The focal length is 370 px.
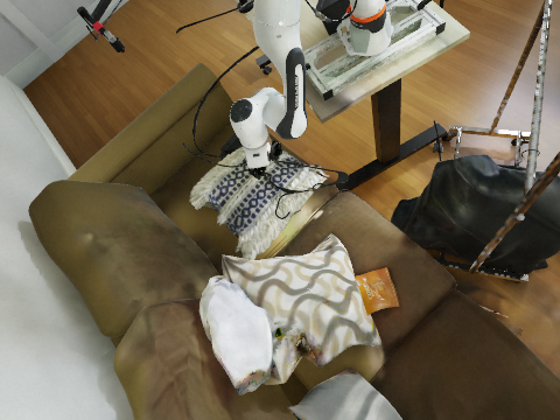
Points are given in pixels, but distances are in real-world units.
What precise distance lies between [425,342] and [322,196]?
65.4cm

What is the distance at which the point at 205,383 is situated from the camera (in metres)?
1.01

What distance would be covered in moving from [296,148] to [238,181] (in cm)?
81.1

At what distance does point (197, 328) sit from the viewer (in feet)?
3.63

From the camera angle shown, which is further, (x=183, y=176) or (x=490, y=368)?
(x=183, y=176)

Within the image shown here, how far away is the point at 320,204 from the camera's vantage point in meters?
1.50

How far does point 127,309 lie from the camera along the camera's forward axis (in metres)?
1.10

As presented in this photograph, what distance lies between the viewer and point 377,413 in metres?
1.02

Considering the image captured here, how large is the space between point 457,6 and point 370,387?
2316 mm

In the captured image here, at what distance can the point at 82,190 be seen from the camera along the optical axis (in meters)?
1.41

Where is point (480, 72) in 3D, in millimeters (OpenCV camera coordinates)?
(1128, -772, 2037)

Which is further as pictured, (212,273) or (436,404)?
(212,273)

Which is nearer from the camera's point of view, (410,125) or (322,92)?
(322,92)

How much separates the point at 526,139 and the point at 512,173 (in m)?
0.92

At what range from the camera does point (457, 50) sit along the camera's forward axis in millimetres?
2140

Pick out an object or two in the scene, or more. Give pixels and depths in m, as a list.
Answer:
- wavy patterned pillow [319,299]: 1.121 m
- black coat hanger [342,175]: 1.357 m
- orange bag [377,299]: 1.242 m
- white cloth [245,324]: 1.085 m

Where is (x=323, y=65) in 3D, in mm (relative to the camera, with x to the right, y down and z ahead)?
(172, -563, 1425)

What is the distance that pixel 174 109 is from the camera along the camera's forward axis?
5.452 feet
